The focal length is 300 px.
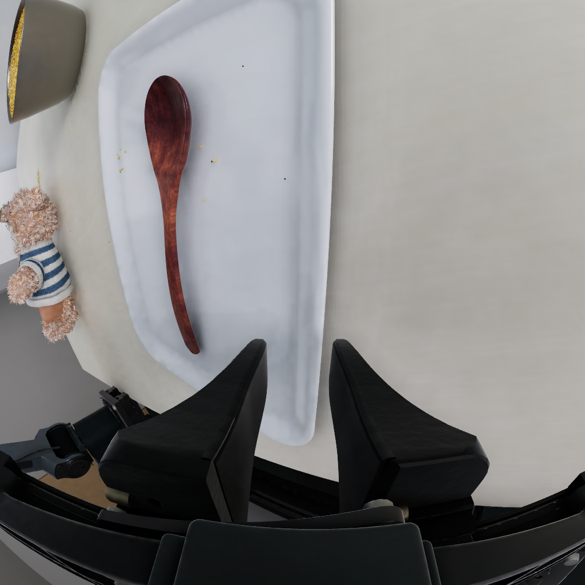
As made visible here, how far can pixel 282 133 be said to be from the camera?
110 mm

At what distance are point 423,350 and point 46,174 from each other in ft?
1.889

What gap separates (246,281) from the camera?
0.154 metres

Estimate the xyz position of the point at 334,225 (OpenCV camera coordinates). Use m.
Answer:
(0.017, -0.027, 0.118)

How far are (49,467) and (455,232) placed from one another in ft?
1.953

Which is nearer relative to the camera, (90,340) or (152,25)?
(152,25)

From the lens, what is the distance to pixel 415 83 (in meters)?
0.078

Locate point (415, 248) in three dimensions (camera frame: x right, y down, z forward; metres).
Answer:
(0.045, -0.016, 0.103)

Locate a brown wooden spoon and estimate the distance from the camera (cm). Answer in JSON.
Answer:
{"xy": [159, 124], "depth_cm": 13.9}

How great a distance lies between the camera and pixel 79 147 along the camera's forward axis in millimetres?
243

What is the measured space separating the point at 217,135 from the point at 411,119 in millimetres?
89

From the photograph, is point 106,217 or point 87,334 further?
point 87,334

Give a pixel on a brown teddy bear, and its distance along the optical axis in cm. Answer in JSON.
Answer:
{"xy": [55, 288], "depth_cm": 36.8}

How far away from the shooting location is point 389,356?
126 millimetres

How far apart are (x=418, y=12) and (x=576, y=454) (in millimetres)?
193

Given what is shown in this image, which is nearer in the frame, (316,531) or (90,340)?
(316,531)

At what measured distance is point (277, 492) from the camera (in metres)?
0.299

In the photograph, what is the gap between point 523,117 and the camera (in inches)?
2.47

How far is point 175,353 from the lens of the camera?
0.795 ft
